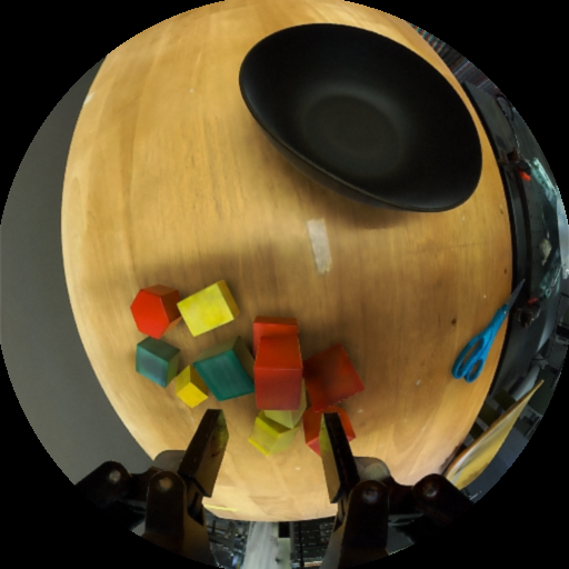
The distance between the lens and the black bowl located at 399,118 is 0.12m.
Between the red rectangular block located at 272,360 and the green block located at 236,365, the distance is 0.04m.
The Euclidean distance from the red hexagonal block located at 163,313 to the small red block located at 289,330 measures 0.09m.
